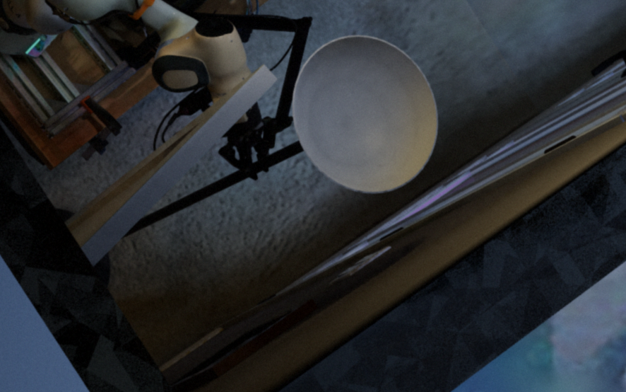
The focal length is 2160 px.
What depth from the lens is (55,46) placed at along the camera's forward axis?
474.5cm

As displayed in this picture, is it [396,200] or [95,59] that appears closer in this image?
[95,59]

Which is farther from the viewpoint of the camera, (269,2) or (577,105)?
(269,2)

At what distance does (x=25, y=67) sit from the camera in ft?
15.44

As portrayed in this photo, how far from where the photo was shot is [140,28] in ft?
15.86

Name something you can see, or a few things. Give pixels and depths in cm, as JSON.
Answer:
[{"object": "white door", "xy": [97, 221], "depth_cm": 373.8}, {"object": "floor lamp", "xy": [357, 97], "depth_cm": 387.0}]

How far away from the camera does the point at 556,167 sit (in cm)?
367.1

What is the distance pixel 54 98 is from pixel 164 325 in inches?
37.94

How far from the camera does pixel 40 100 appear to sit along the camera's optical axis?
15.296 feet

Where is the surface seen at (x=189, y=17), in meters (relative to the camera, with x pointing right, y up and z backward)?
(-0.236, 0.342, -4.129)

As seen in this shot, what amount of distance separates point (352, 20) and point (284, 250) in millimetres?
696

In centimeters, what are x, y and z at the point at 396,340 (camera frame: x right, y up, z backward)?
(15.9, -27.7, -413.6)

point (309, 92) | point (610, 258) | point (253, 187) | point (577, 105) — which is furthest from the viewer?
point (253, 187)

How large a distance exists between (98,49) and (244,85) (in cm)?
133.4

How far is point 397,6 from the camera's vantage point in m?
5.98

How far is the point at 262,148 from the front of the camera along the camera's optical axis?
4.20 metres

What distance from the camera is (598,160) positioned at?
3.27 m

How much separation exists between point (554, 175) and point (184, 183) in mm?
2216
